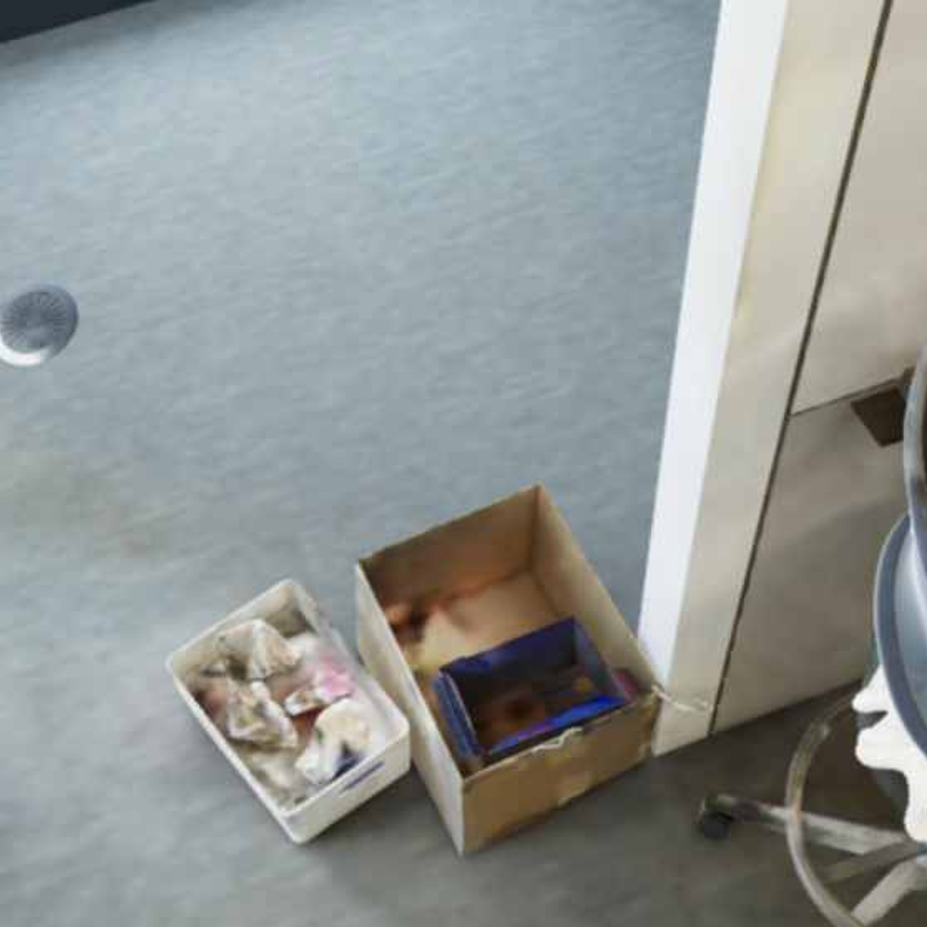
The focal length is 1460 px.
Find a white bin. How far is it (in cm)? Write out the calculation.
Position in the image: (306, 814)
Endpoints: (223, 619), (366, 800)
Apparent size = sqrt((366 - 223)^2 + (800 - 619)^2) = 231 px
True size ≈ 40.7 cm
Distance = focal length * true size / apparent size = 1460 * 40.7 / 231 = 257.2 cm
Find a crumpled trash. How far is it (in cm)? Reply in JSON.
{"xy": [243, 721], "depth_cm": 248.8}
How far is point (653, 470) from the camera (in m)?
2.878
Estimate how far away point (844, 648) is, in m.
2.465
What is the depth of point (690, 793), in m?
2.508
